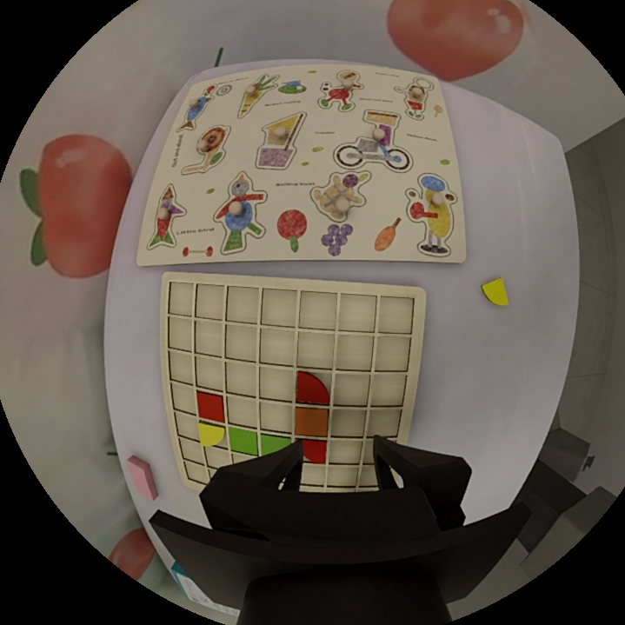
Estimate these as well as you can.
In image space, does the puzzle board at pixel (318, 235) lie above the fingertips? Yes
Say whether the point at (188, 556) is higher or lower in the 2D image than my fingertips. Lower
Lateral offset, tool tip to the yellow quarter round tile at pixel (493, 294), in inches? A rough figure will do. 5 inches to the right
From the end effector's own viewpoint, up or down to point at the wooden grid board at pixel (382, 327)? Up
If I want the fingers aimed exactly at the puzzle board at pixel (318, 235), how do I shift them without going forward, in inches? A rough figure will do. 1 inch to the left, then 5 inches up
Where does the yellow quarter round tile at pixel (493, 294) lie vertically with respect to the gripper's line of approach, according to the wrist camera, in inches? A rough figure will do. 4 inches up
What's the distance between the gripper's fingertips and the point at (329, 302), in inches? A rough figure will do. ~4 inches
